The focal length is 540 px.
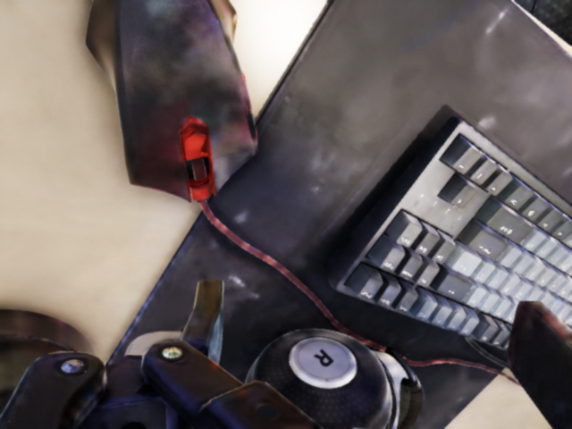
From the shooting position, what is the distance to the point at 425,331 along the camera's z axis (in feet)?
1.542

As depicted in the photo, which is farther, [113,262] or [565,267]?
[565,267]

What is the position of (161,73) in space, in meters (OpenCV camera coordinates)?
(-0.051, -0.058, 0.221)

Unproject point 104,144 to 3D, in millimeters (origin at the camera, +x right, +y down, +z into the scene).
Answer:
(-92, -36, 272)

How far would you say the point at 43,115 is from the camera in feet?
0.832

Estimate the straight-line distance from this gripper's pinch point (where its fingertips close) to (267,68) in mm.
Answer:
154

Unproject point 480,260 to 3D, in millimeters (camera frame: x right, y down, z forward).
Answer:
(138, 33, 380)

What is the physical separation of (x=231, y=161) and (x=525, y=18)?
7.57 inches

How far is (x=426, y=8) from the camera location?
287mm

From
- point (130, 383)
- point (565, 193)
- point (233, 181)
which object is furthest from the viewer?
point (565, 193)

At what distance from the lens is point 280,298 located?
1.247 feet

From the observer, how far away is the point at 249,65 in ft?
0.902

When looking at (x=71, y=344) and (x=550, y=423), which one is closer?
(x=550, y=423)

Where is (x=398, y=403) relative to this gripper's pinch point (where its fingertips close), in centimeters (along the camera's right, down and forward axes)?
(5.3, 10.4, 20.2)

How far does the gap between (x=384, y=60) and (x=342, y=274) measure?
0.136 m

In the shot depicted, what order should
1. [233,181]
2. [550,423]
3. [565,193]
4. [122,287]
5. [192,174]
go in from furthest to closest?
1. [565,193]
2. [122,287]
3. [233,181]
4. [192,174]
5. [550,423]

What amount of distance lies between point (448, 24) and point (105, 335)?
11.08 inches

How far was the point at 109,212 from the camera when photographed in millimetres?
296

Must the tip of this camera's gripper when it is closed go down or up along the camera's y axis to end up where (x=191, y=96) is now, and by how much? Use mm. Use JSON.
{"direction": "up", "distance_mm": 78}

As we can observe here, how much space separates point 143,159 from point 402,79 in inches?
6.05

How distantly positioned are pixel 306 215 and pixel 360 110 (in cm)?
7.6

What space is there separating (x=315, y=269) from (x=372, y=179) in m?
0.077

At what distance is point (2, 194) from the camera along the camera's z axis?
0.883 feet

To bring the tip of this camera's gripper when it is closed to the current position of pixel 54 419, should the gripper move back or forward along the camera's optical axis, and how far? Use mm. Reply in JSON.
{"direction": "back", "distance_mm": 82}

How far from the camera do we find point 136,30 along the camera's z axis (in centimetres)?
21.5

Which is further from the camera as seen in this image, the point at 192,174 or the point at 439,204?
the point at 439,204

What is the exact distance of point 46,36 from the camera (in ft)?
0.770
